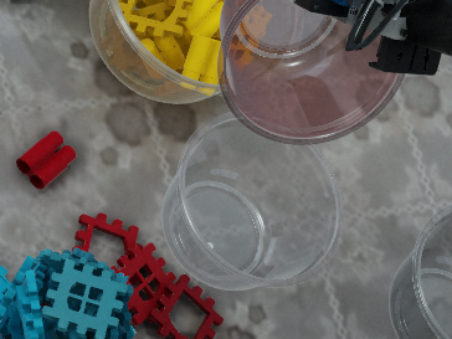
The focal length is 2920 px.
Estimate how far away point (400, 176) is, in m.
2.38
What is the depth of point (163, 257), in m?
2.27
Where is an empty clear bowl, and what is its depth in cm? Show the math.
Location: (262, 204)
Edges: (171, 180), (338, 244)
Size in pixels = √((338 − 171)² + (244 − 180)²) = 179 px
Physical size ≈ 14.3 cm
Distance = focal length × physical size ÷ size in pixels = 2920 × 14.3 ÷ 179 = 233.3 cm
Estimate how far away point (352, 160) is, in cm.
237.2
